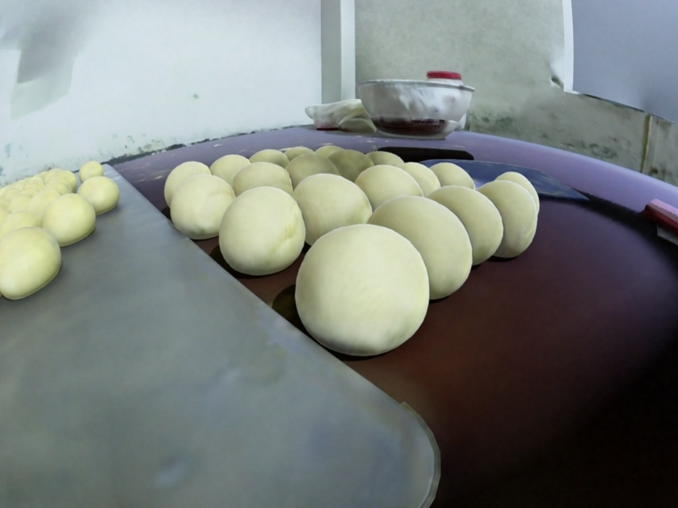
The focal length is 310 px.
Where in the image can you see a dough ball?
(255, 236)

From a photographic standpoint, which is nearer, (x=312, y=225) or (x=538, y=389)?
(x=538, y=389)

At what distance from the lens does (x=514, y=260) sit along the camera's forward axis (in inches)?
4.32

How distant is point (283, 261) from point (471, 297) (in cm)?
6.1

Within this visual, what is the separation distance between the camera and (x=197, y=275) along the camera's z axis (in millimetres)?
91

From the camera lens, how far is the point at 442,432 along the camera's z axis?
0.050 meters

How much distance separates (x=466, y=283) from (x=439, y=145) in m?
0.381

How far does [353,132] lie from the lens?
554 millimetres

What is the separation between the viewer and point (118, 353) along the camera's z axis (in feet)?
0.189

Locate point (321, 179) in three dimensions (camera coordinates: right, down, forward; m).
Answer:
(-0.006, -0.027, 0.111)

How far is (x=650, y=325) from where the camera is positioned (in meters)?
0.066

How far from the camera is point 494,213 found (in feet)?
0.310

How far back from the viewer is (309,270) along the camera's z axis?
2.65 inches

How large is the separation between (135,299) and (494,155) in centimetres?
42.7

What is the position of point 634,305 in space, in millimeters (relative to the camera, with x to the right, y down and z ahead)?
(111, 19, 77)

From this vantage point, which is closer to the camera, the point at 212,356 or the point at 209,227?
the point at 212,356

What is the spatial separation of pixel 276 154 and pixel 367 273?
13.9cm

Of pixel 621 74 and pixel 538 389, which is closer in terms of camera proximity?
pixel 538 389
